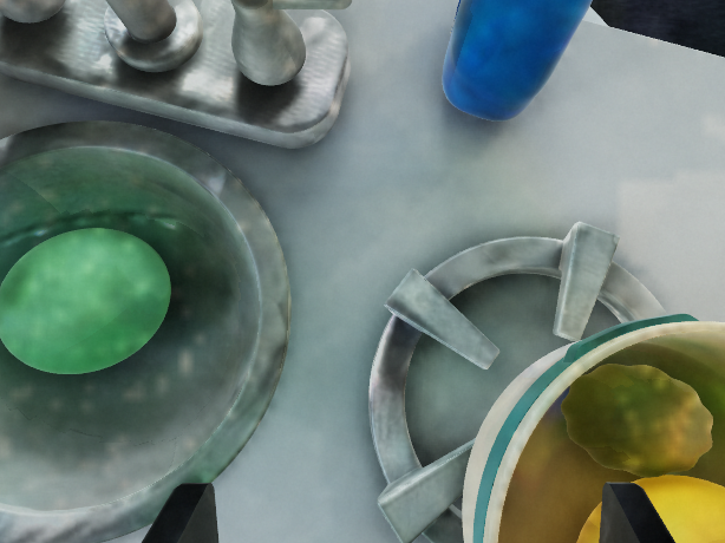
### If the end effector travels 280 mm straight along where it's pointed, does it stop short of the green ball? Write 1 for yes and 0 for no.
0

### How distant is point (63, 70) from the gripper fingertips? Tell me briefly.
215 mm.

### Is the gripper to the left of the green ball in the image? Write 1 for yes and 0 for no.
0

